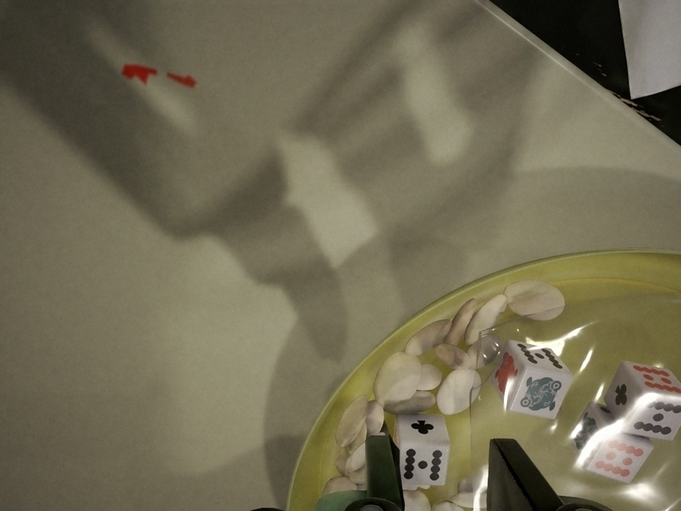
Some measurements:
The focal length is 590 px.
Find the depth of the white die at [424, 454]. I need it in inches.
7.0 inches.
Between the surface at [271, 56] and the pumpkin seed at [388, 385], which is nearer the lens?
The surface at [271, 56].
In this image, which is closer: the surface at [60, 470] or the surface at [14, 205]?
The surface at [14, 205].
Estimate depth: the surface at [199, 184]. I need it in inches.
6.6 inches.
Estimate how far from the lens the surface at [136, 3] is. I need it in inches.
6.0 inches.
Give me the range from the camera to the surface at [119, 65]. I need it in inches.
6.2 inches.
